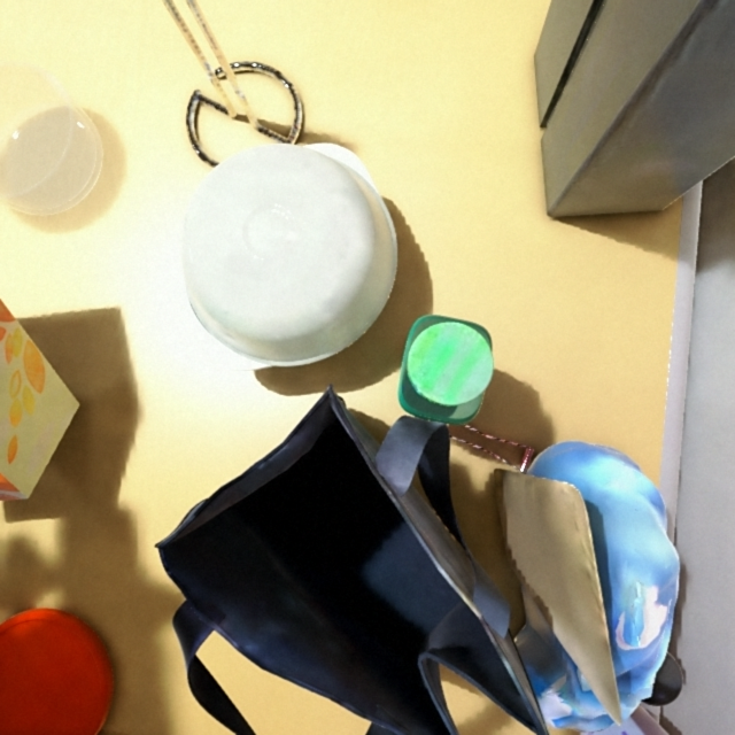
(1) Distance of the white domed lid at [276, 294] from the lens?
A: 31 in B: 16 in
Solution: B: 16 in
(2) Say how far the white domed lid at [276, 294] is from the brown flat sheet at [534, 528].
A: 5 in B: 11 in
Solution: B: 11 in
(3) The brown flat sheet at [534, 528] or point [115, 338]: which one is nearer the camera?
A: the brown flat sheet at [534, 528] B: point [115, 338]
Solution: A: the brown flat sheet at [534, 528]
